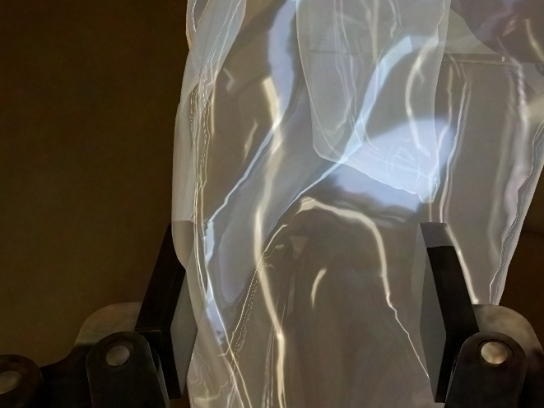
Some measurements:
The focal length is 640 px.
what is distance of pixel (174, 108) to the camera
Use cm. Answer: 21.9
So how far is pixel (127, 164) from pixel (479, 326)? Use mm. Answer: 118
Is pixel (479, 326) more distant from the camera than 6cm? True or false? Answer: true
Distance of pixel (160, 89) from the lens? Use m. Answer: 0.208
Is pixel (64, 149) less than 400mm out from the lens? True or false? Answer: true
